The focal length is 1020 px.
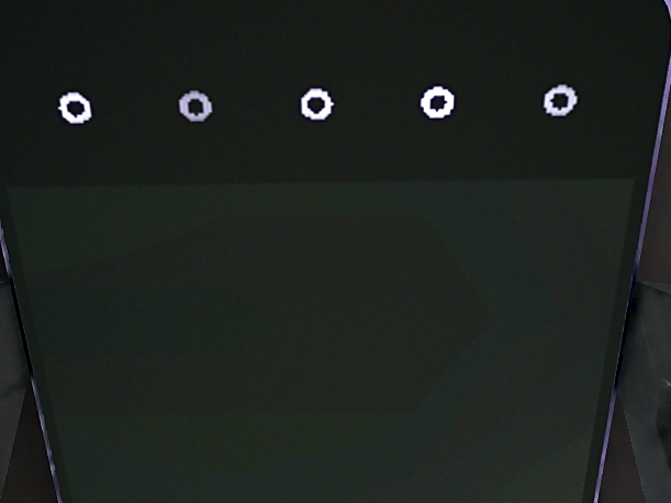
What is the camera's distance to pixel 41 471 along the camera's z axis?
0.590 feet

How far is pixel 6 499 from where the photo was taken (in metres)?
0.18

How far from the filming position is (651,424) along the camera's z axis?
0.12 meters

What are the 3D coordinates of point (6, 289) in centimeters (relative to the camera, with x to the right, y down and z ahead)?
(-3.9, 0.4, 12.0)

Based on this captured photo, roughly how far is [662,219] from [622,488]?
0.05 meters

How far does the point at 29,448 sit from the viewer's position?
6.99 inches

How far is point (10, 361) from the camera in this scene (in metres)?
0.12

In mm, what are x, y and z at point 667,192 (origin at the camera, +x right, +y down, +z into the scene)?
(51, -9, 158)

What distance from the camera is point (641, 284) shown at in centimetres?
12.1

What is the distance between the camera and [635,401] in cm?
12.3

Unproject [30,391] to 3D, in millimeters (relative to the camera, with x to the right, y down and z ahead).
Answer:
(-52, 24, 172)

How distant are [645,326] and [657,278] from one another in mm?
48

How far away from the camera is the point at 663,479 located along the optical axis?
0.11 m

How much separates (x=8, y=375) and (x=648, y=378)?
75mm

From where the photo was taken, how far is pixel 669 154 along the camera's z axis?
0.15 m
